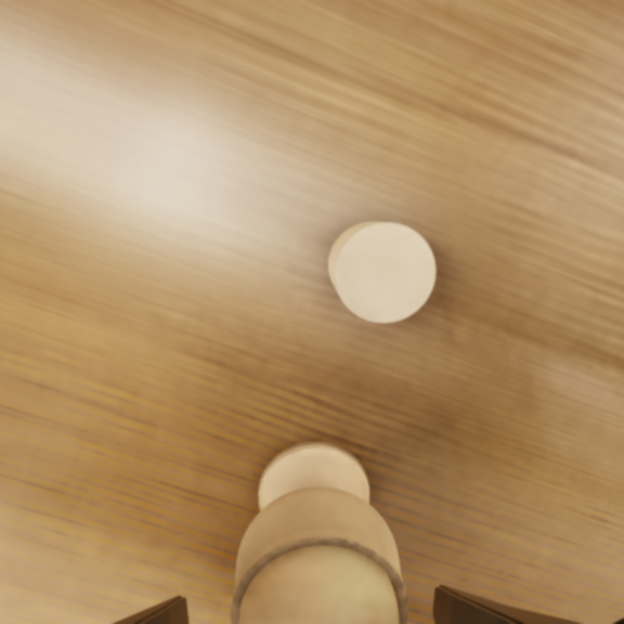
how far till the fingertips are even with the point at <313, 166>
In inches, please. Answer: 2 in
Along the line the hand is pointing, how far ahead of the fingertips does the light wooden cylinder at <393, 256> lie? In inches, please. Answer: 1 in
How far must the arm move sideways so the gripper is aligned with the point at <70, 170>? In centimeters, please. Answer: left 8 cm
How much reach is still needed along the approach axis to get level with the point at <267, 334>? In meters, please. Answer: 0.05 m
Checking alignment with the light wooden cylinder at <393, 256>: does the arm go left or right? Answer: right
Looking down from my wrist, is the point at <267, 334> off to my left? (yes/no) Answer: yes
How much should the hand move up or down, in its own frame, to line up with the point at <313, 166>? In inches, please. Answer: up 5 in
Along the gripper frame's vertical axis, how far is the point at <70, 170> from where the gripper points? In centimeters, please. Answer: up 12 cm
